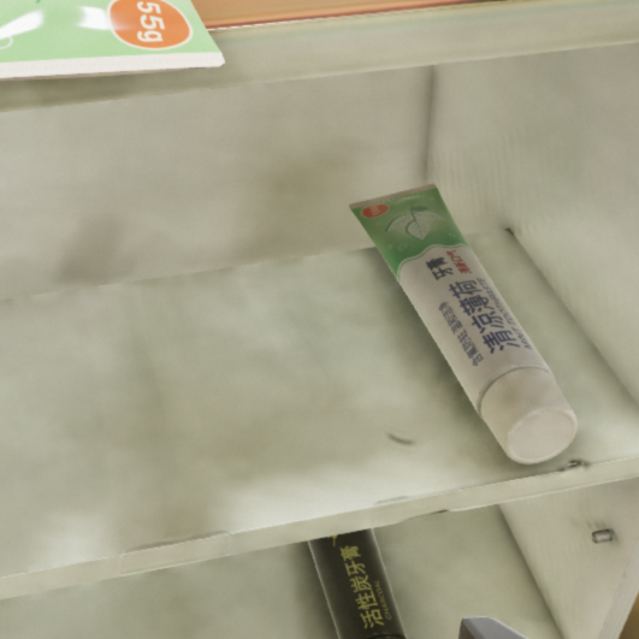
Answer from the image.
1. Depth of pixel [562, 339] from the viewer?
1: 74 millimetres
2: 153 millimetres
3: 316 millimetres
3
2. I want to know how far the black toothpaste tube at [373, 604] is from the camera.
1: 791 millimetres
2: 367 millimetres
2
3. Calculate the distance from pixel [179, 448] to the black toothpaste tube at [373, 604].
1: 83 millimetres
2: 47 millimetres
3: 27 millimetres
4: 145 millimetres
4
